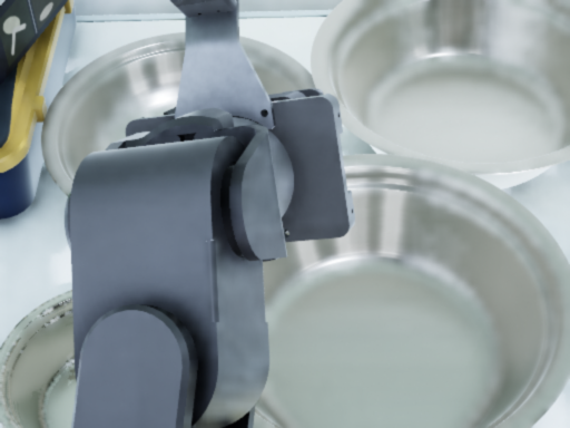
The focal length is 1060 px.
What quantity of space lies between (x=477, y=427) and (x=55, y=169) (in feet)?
1.14

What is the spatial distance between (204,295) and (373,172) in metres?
0.39

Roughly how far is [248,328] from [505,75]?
568 mm

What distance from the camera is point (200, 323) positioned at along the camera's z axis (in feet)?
1.25

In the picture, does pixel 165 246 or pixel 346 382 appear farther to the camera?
pixel 346 382

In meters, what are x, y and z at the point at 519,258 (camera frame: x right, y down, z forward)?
(0.157, 0.029, 0.711)

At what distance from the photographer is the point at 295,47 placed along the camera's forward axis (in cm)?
94.8

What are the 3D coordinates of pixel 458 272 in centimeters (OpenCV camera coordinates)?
(12.3, 4.2, 75.5)

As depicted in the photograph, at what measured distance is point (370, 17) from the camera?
89.1 cm

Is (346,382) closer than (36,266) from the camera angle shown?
Yes

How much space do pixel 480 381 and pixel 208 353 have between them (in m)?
0.37

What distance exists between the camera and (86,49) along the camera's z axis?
0.95 m

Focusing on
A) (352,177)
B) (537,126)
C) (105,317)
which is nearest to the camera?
(105,317)

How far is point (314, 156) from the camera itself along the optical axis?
481 millimetres

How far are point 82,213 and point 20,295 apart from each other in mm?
390

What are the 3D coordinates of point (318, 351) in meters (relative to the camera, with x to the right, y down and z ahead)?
(0.023, 0.094, 0.725)

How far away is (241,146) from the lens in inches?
16.54

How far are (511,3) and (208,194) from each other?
23.13 inches

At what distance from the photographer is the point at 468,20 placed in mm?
917

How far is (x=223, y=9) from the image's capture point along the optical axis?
47.8 cm

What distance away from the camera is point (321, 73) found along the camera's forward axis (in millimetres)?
820

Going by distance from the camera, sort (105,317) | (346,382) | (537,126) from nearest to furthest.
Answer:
(105,317), (346,382), (537,126)

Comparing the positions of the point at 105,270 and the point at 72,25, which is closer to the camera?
the point at 105,270
